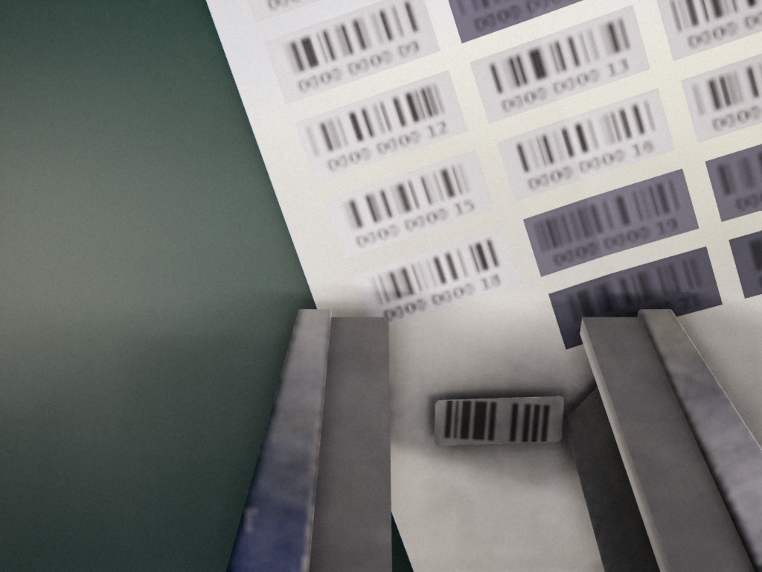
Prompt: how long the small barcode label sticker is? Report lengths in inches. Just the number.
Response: 0.7

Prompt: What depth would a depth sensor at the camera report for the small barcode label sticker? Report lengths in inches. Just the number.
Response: 5.0

